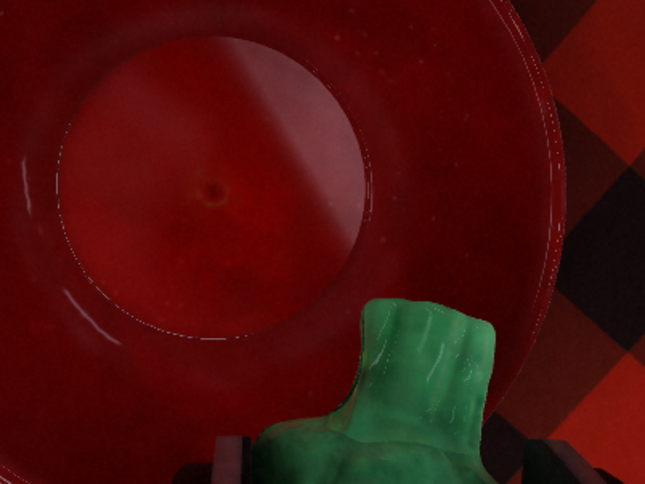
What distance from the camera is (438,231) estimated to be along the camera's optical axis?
0.794 feet

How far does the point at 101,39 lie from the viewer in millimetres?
234

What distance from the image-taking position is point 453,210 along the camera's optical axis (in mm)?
238

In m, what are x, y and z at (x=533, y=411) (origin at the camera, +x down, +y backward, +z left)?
(0.053, -0.274, -0.066)

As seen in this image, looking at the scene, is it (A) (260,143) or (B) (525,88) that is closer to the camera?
(B) (525,88)

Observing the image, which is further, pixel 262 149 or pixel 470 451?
pixel 262 149

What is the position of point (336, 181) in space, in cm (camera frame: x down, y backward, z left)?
(-1.7, -25.2, -0.4)

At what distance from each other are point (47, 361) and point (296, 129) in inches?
3.71

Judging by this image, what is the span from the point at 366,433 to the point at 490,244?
0.086m

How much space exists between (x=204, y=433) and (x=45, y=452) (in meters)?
0.045

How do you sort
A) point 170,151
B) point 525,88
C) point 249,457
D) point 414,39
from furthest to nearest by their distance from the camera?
point 170,151
point 414,39
point 525,88
point 249,457

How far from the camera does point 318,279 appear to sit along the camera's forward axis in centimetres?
25.7

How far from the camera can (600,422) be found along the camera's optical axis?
0.908 feet

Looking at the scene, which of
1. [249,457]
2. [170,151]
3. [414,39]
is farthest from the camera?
[170,151]

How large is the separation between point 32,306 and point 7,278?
11 millimetres

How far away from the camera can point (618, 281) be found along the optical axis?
0.269m

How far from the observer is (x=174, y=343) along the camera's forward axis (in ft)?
0.837

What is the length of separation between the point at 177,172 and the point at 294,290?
1.91 inches

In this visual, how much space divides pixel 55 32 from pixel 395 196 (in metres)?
0.102

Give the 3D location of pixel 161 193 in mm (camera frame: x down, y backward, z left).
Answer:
(-14, -248, 46)

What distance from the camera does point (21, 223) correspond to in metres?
0.239

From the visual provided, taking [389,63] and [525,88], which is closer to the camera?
[525,88]

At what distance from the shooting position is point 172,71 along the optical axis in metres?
0.241
